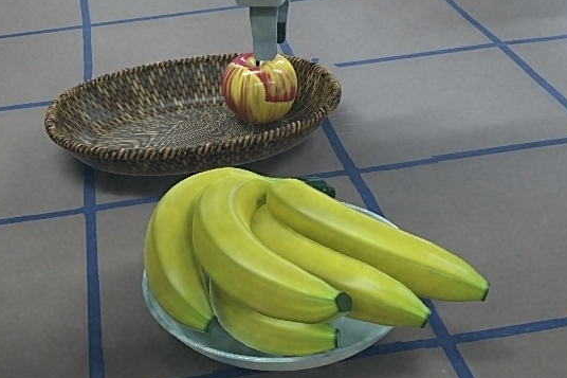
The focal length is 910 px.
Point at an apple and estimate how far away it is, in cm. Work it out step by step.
Location: (258, 104)
Edges: (221, 85), (296, 91)
Span in the image = sqrt((296 - 221)^2 + (91 - 85)^2) = 75 px
Physical span ≈ 7.5 cm
Depth = focal length * physical span / span in the image = 910 * 7.5 / 75 = 91.0 cm
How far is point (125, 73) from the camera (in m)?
0.969
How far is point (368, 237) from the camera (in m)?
0.608
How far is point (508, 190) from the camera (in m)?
0.787
